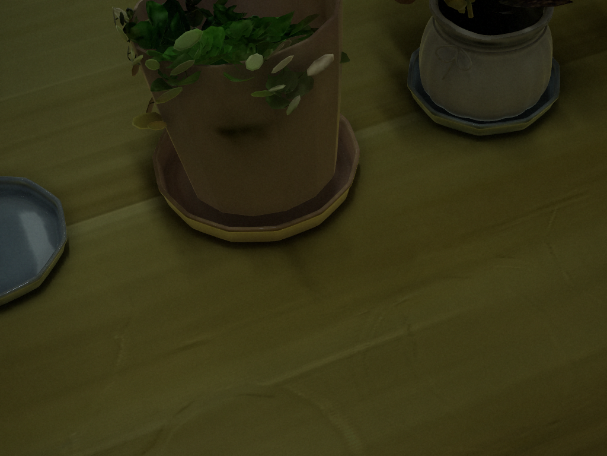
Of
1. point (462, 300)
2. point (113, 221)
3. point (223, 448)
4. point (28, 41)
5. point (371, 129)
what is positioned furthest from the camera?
point (28, 41)

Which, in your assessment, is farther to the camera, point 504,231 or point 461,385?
point 504,231

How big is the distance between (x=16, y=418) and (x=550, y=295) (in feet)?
1.07

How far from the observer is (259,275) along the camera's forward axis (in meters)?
0.72

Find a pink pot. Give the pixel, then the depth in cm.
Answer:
(255,110), 65.8 cm

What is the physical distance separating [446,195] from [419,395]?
0.16 m

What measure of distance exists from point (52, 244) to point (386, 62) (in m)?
0.29

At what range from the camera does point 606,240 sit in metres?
0.72

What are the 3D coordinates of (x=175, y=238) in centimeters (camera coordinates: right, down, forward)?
(-8.3, 0.7, 73.9)

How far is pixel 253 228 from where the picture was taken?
28.23 inches

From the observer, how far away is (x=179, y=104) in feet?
2.18

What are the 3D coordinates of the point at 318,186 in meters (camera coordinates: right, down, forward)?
(0.009, -0.027, 0.726)

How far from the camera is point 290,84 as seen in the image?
63.5 centimetres

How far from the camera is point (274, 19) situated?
0.67 meters

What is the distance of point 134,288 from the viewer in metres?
0.71

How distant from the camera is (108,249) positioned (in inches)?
28.95

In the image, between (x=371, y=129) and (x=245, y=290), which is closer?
(x=245, y=290)
